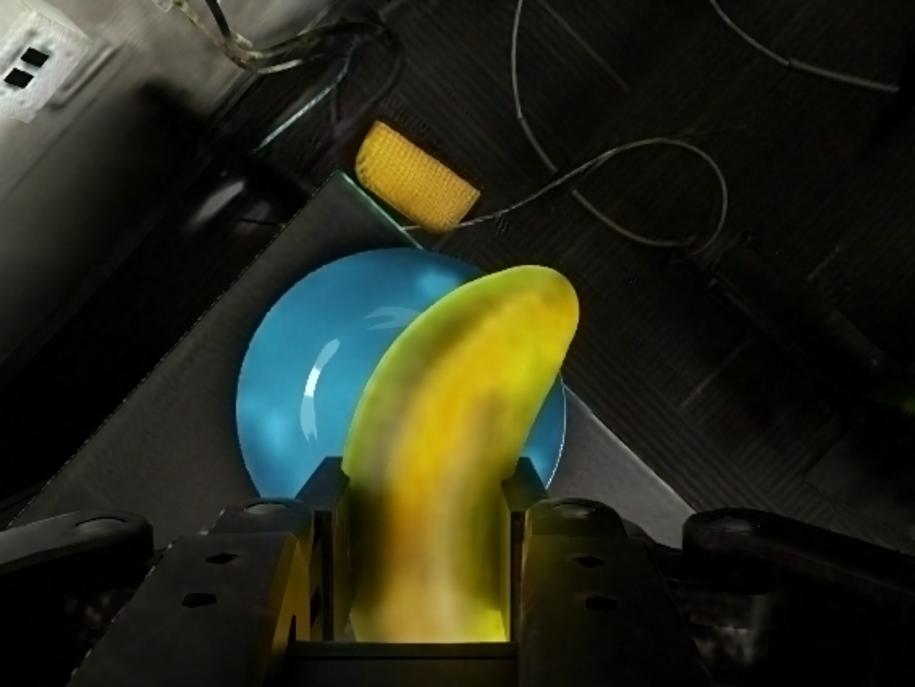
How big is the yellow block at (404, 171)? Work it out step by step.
Real span ≈ 15.0 cm
Endpoints: (362, 142), (465, 214)
Span in the image = √((465 − 362)² + (214 − 142)²) = 126 px
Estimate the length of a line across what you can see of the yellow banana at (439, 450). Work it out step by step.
Real span ≈ 2.8 cm
Endpoints: (349, 430), (515, 468)
Span in the image = √((515 − 349)² + (468 − 430)²) = 170 px
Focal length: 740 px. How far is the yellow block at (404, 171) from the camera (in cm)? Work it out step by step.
Distance from the camera = focal length × real span / span in the image = 740 × 15.0 / 126 = 88.1 cm
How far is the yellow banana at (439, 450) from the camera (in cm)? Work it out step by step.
Distance from the camera = focal length × real span / span in the image = 740 × 2.8 / 170 = 12.2 cm
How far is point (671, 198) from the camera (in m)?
0.973
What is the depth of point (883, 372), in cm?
90.7
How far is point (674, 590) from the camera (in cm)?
8.4
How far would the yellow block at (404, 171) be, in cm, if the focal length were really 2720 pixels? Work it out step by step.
Distance from the camera = focal length × real span / span in the image = 2720 × 15.0 / 126 = 323.8 cm
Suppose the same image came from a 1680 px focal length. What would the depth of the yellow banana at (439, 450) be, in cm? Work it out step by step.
Distance from the camera = focal length × real span / span in the image = 1680 × 2.8 / 170 = 27.7 cm
